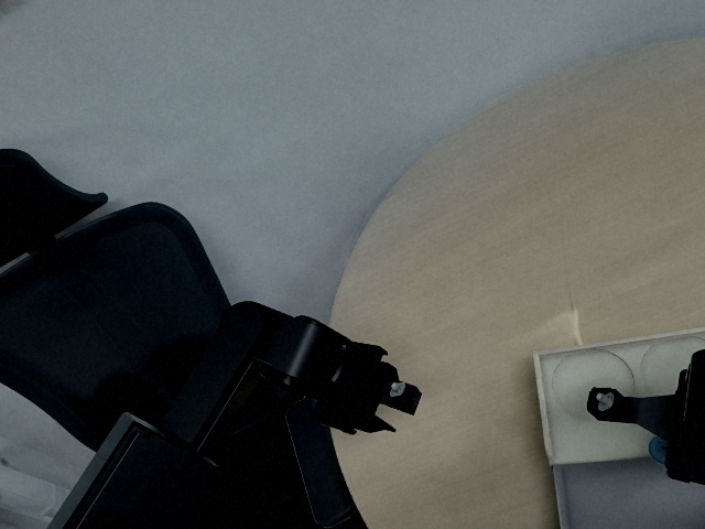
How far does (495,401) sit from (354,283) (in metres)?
0.34

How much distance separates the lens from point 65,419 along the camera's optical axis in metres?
1.29

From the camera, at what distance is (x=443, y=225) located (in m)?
1.11

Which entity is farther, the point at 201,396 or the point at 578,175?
the point at 578,175

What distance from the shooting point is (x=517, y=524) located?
0.81 m

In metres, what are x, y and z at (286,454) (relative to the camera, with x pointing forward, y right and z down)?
(1.302, -0.135, 0.391)

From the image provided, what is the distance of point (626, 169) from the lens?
1.01 m

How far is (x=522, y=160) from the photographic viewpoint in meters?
1.11

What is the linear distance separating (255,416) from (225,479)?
151mm

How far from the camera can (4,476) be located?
1.35 m

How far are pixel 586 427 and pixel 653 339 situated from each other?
0.14 metres

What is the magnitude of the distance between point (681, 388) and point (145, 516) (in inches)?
19.38

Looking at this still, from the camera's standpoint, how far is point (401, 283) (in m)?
1.08

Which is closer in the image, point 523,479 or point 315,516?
point 523,479

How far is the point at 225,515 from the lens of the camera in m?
1.19

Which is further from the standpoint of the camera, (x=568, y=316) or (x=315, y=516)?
(x=315, y=516)

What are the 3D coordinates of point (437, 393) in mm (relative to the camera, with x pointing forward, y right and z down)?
(945, 127, 193)

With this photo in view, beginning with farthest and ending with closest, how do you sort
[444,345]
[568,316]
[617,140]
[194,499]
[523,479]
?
[617,140] → [444,345] → [568,316] → [523,479] → [194,499]

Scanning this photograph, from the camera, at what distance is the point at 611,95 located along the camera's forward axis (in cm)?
110.0

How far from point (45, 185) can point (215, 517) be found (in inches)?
26.75

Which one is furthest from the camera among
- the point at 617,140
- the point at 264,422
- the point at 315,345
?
the point at 264,422

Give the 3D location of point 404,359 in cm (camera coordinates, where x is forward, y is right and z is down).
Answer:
(100.0, 8.2, 15.0)

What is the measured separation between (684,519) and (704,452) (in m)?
0.23
